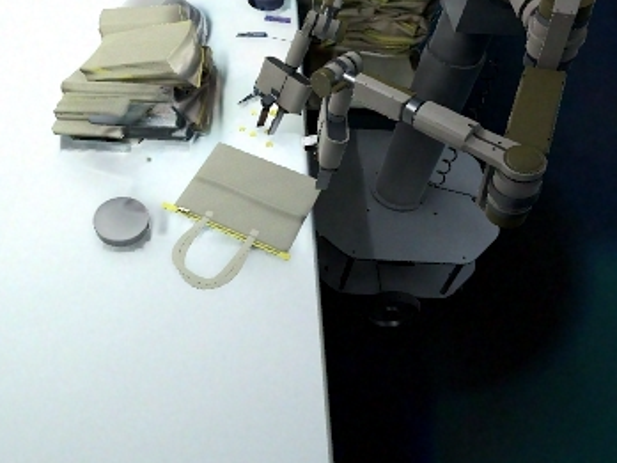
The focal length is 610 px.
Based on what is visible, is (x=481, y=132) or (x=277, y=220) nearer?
(x=481, y=132)

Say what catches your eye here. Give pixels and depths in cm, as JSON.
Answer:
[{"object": "beige tote bag", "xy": [266, 190], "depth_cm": 151.7}, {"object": "stacked bags", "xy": [78, 82], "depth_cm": 149.8}]

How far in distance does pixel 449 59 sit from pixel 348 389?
1.080m

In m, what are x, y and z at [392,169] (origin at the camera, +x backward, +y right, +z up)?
(-1.979, 0.258, 0.196)

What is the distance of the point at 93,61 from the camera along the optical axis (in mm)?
1520

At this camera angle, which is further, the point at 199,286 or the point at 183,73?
the point at 183,73

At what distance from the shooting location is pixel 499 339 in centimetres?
227.8

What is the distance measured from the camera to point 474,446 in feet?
6.661

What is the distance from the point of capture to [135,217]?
1.381 metres

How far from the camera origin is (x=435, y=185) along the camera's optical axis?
6.900 ft

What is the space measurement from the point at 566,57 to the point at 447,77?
477 millimetres

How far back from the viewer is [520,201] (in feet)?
3.411

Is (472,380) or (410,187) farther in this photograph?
(472,380)

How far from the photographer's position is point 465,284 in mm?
2397

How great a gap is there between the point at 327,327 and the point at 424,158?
0.686 metres

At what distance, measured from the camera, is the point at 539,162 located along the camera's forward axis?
1.007 m

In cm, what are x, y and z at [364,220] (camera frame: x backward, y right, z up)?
(-203.1, 17.5, 3.6)

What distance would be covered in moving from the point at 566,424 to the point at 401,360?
53.6 centimetres
